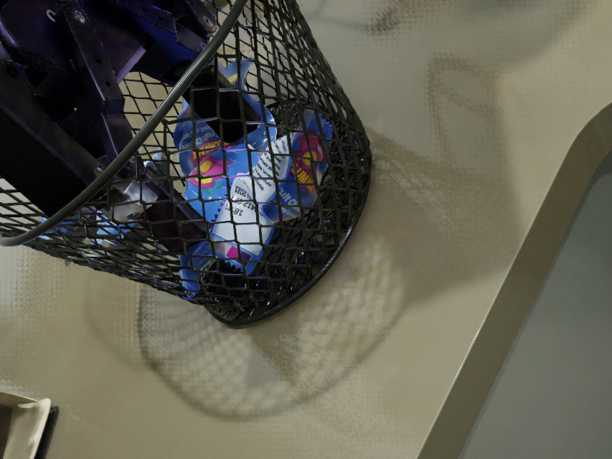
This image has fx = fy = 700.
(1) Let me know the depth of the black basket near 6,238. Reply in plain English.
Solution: The range from the camera to the black basket near 6,238 is 26.6 cm.
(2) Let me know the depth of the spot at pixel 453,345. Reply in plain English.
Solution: The range from the camera to the spot at pixel 453,345 is 23.9 cm.
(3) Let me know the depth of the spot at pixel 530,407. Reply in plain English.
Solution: The range from the camera to the spot at pixel 530,407 is 26.6 cm.
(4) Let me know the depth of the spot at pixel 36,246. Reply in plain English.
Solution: The range from the camera to the spot at pixel 36,246 is 27.6 cm.
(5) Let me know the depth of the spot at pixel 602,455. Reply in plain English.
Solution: The range from the camera to the spot at pixel 602,455 is 30.3 cm.
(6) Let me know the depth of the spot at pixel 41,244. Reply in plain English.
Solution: The range from the camera to the spot at pixel 41,244 is 26.7 cm.
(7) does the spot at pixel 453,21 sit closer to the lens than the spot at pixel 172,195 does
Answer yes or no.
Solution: no
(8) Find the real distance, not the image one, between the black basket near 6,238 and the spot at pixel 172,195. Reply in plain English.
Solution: As the crow flies, the black basket near 6,238 to the spot at pixel 172,195 is 7.1 cm.
